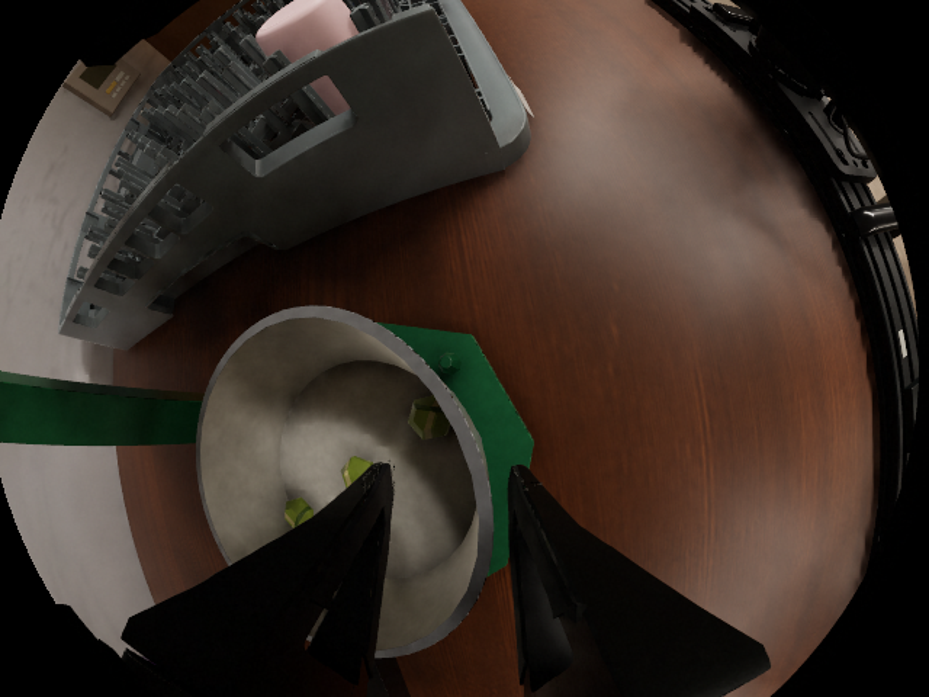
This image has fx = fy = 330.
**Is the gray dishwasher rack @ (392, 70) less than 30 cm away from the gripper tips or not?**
yes

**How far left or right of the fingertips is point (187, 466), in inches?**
left by 8.9 in

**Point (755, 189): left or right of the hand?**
right

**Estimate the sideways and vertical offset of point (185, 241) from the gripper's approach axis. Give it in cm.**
left by 17.1 cm, up by 7.6 cm

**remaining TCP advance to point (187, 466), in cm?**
7.0 cm

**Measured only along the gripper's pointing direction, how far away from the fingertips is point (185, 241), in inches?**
3.6 in

